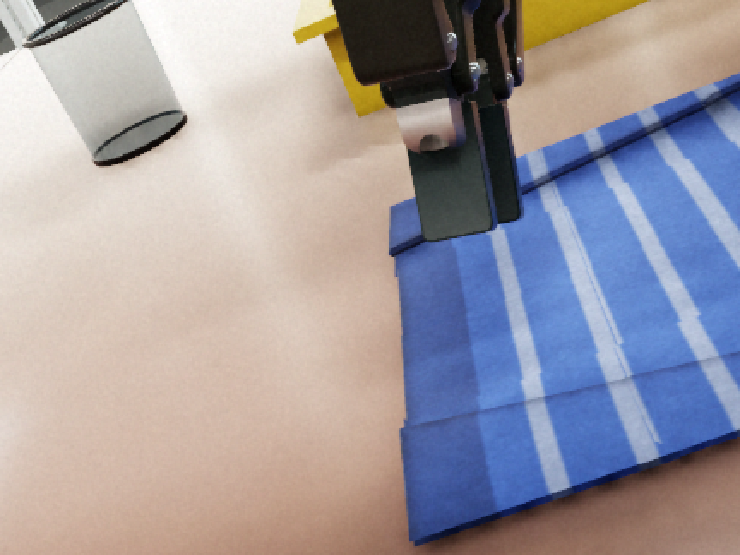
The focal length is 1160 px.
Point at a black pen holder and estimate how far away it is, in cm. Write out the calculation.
Position in the image: (100, 33)
Edge pixels: (61, 103), (157, 56)
Size in the image = sqrt((157 - 61)**2 + (103 - 56)**2) = 107 px
Physical size ~ 7.8 cm
Distance from the camera = focal length * physical size / size in the image = 1160 * 7.8 / 107 = 84.6 cm
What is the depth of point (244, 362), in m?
0.502
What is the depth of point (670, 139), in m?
0.499
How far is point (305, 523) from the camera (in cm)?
38.3
